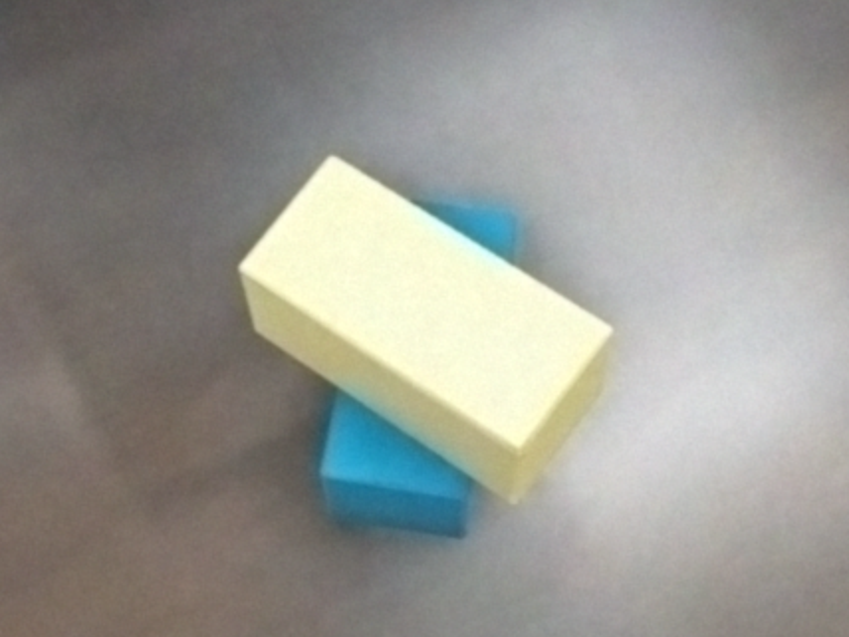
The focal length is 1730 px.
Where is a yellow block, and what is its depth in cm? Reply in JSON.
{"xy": [512, 364], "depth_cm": 29.3}
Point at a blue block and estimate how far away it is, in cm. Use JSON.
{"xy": [363, 491], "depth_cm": 32.3}
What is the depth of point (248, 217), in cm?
37.2
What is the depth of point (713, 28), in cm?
37.3
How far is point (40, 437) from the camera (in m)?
0.360
